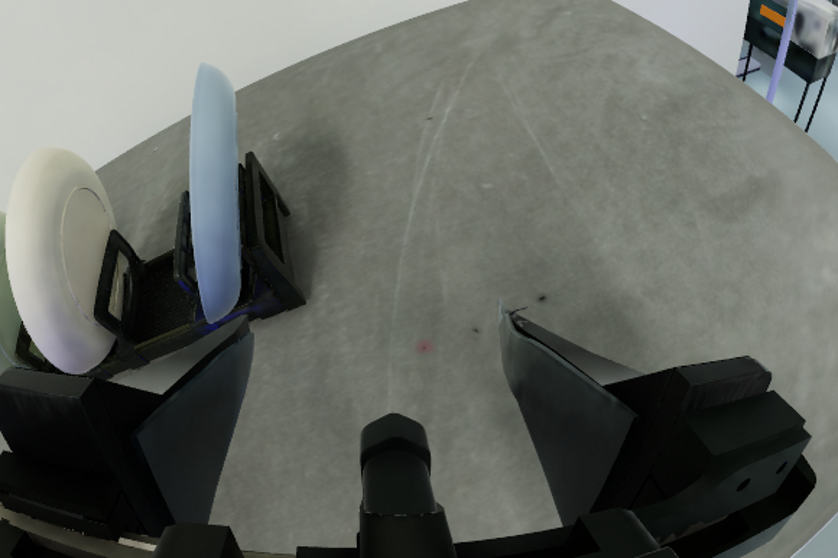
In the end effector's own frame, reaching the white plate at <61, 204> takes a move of 23.1 cm to the left, 1.0 cm up and 15.2 cm forward.
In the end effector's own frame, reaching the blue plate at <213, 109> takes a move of 9.0 cm to the left, 6.6 cm up and 13.2 cm forward.
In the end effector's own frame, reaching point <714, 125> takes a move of 34.2 cm to the right, 6.7 cm up and 22.1 cm forward.
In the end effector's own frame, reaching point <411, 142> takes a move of 4.6 cm to the right, 2.0 cm up and 32.0 cm forward.
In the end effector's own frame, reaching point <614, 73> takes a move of 28.0 cm to the right, 10.9 cm up and 32.9 cm forward.
